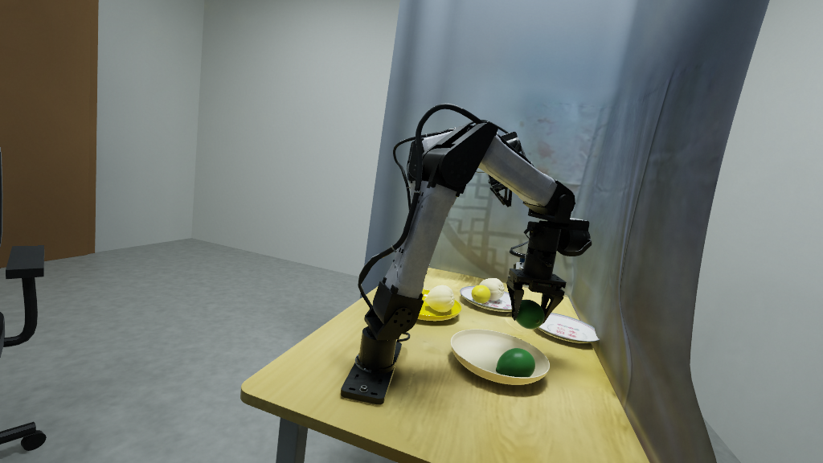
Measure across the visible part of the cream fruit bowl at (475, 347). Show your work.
Actual size: about 19.0 cm
Edge pixels: (451, 341), (546, 373)
Size in the image = sqrt((546 - 451)^2 + (373 - 341)^2) = 100 px
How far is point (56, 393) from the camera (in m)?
1.50
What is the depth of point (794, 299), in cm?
157.7
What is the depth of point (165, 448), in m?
1.31
